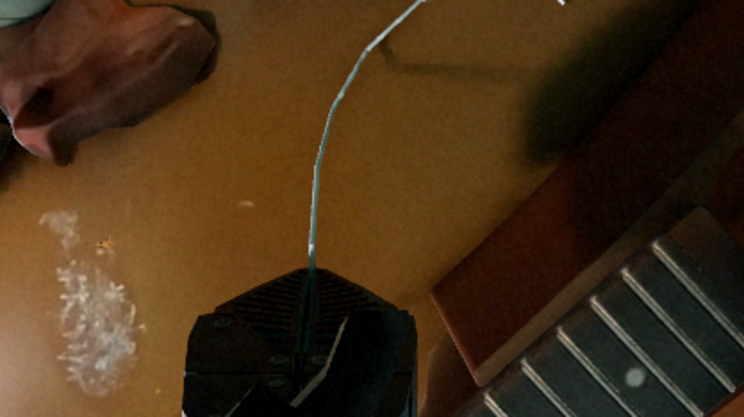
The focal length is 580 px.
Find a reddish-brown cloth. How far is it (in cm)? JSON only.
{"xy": [116, 47], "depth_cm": 27.1}
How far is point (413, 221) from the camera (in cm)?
27.7
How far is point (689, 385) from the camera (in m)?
0.18
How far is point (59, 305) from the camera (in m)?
0.28
